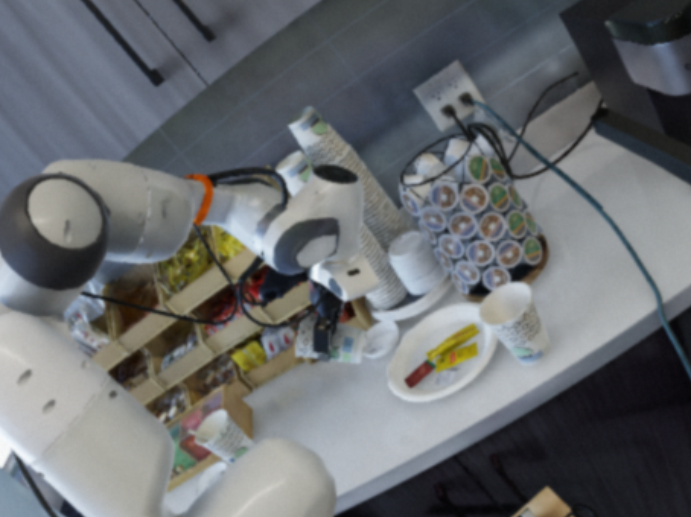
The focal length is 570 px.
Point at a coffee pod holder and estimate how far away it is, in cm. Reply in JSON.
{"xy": [492, 247], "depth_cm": 92.9}
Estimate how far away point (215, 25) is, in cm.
76.9
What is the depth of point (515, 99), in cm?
118.4
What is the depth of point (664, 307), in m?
0.742
